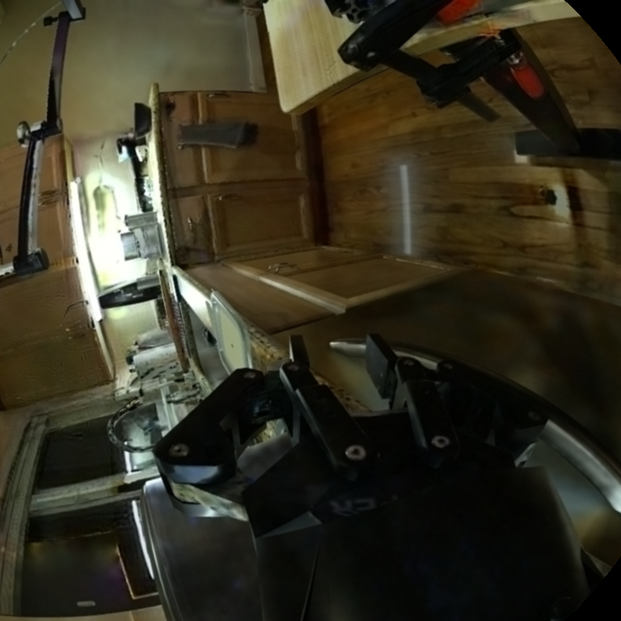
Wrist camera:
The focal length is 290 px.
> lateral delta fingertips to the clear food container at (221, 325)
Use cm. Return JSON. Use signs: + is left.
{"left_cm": 14.2}
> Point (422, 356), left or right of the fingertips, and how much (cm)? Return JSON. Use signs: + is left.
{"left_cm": -11.4}
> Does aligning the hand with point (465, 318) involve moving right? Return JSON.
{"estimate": true}
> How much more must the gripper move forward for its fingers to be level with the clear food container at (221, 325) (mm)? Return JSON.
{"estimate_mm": 377}
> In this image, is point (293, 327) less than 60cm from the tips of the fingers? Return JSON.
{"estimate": true}
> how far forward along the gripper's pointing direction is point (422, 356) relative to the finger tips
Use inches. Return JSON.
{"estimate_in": 3.5}
